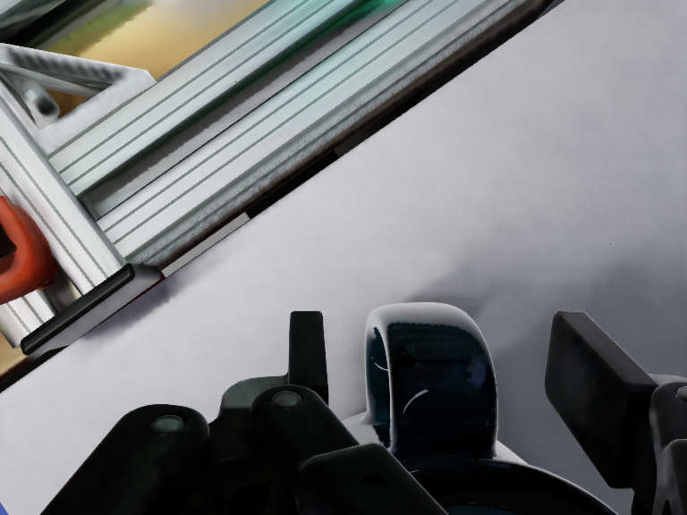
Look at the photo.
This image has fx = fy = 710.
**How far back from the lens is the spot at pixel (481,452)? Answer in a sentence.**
Along the camera's viewing axis, the spot at pixel (481,452) is 16.0 cm out.

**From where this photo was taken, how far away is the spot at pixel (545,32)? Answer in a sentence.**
The spot at pixel (545,32) lies at roughly 24.6 cm from the camera.

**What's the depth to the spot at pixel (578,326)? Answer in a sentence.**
In this image, the depth of the spot at pixel (578,326) is roughly 15.2 cm.

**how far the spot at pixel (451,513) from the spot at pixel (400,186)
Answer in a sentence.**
The vector from the spot at pixel (451,513) to the spot at pixel (400,186) has a length of 10.8 cm.

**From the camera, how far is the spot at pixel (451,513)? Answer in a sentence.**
The distance between the lens and the spot at pixel (451,513) is 22.5 cm.

